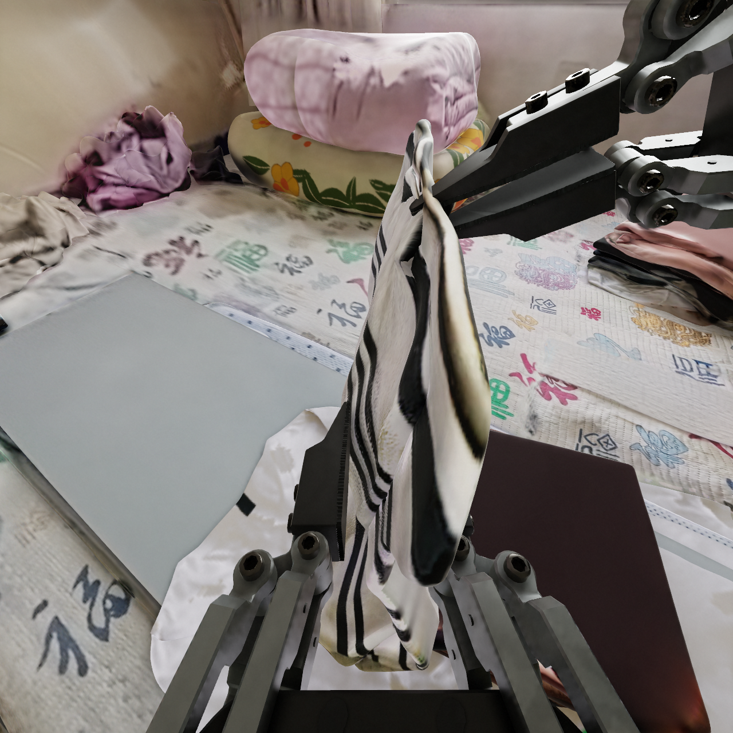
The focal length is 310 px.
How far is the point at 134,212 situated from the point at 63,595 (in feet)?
3.876

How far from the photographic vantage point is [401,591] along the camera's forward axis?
5.29 inches

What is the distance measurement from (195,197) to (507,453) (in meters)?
1.355

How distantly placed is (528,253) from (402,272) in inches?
36.91

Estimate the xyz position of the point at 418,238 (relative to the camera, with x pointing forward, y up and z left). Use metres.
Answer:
(0.108, 0.045, -0.018)

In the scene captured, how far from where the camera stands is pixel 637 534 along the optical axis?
340mm

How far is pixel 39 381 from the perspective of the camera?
59.7 centimetres

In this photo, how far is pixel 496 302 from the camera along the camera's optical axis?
0.730 metres

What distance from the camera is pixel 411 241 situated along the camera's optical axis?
0.109 m

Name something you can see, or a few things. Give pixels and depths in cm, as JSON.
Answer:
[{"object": "purple crumpled cloth", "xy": [99, 172], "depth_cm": 107.0}, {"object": "black crumpled cloth", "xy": [204, 169], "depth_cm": 128.4}, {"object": "pink folded quilt", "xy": [413, 78], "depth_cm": 80.1}, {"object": "grey board", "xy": [155, 408], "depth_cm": 54.5}]

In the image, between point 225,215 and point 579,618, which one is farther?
point 225,215

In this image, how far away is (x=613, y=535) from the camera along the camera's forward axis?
0.337 meters

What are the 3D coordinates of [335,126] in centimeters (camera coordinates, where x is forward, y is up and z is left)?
(95.5, 73.5, 9.4)

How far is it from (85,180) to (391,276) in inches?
59.13

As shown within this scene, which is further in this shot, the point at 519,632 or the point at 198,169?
the point at 198,169

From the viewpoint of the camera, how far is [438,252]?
0.276ft

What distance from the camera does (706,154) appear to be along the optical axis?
0.323ft

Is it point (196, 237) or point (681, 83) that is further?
point (196, 237)
